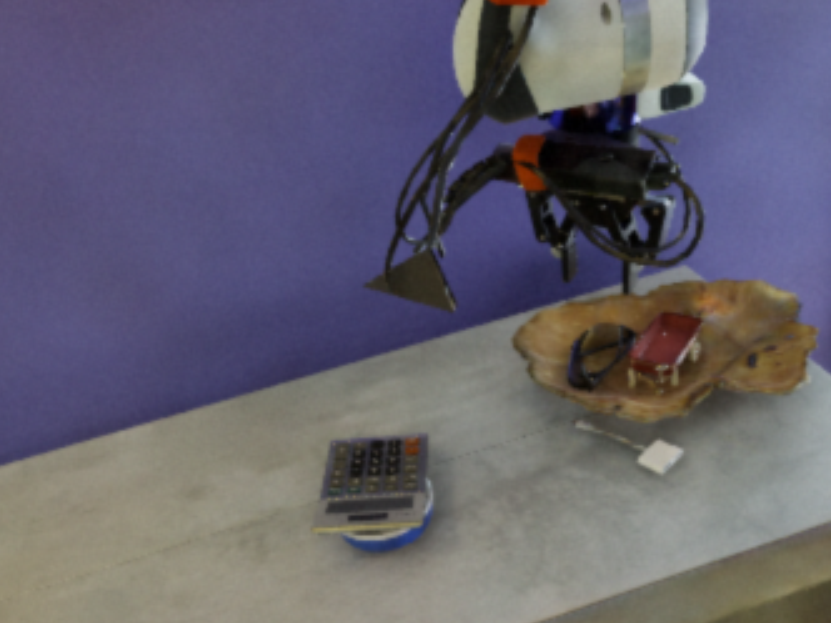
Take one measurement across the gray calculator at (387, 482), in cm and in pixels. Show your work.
Actual span ~ 10.0 cm
Edge pixels: (323, 486), (427, 480)
Span in the image = sqrt((427 - 323)**2 + (486 - 480)**2) = 104 px
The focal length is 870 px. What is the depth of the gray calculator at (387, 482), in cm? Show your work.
Depth = focal length * actual span / span in the image = 870 * 10.0 / 104 = 83.7 cm
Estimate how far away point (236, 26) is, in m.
0.87
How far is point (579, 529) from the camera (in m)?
0.80
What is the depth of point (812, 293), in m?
1.30
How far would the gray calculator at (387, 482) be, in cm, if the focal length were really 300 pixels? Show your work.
Depth = focal length * actual span / span in the image = 300 * 10.0 / 104 = 28.8 cm
